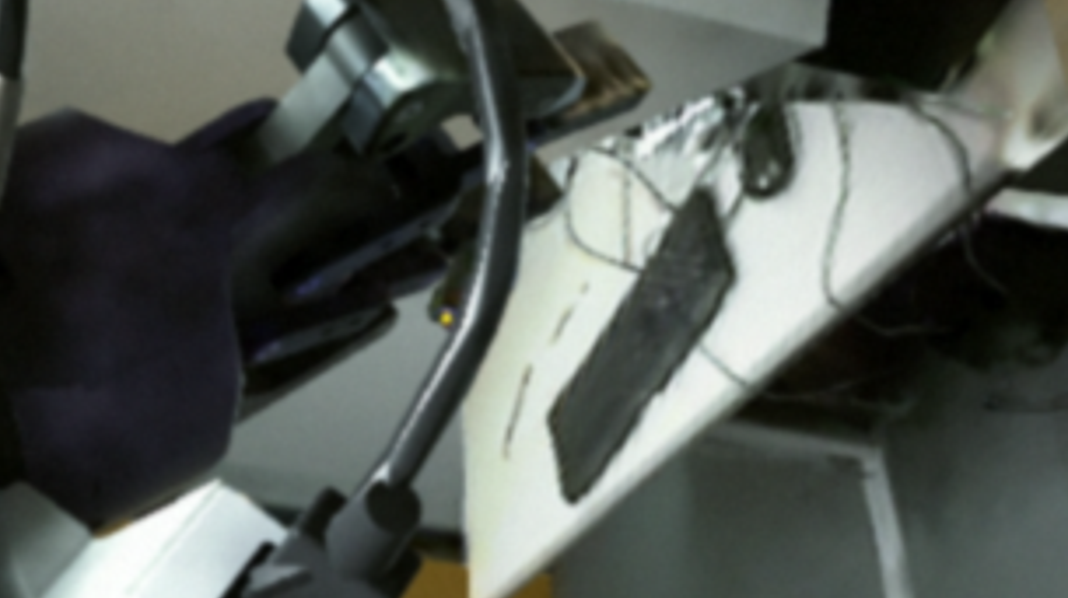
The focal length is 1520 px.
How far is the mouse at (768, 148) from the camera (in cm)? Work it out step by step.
Physical size ≈ 9.8 cm
Edge pixels: (768, 101), (768, 198)
Apparent size = 198 - 101 = 97 px
Depth = focal length · physical size / apparent size = 1520 · 9.8 / 97 = 153.6 cm
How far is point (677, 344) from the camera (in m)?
1.62
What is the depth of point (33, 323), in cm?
23.6
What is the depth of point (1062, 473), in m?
2.08
